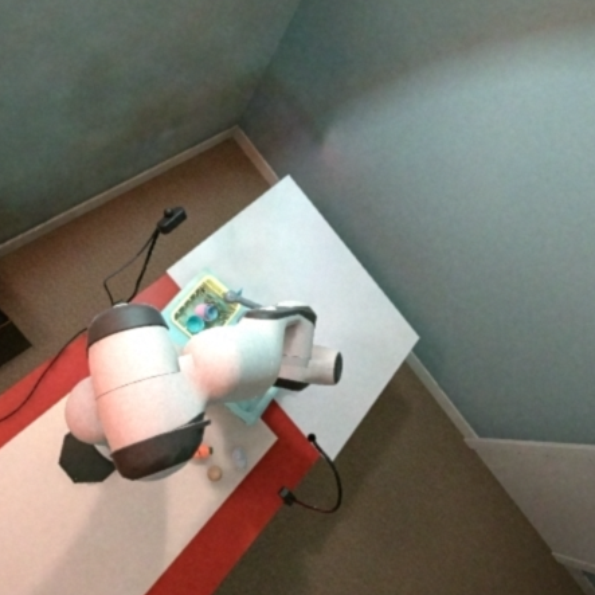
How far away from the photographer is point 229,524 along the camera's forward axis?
3.680ft

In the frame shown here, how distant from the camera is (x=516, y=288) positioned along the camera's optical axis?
1.766 m

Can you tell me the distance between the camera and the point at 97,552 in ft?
3.140

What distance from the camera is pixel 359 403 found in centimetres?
141.4

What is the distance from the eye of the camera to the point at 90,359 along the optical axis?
47.2cm

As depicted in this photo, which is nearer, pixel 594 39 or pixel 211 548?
pixel 211 548

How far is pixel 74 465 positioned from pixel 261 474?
1.691ft

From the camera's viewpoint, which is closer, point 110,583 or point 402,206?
point 110,583

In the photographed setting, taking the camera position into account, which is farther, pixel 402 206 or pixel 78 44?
pixel 402 206

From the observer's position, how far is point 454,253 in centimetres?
185.8

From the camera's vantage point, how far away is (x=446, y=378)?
238.0 cm

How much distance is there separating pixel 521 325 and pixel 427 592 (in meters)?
1.472

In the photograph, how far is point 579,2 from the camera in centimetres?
114.6

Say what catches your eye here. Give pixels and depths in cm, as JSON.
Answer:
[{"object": "yellow dish rack", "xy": [206, 281], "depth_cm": 116.1}]

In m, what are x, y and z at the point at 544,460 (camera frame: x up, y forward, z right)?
(-0.827, 2.220, 1.245)

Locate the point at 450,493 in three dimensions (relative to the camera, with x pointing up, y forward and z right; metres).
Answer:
(-1.111, 2.416, 0.853)

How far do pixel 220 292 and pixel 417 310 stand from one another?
1.346m

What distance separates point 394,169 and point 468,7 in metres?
0.619
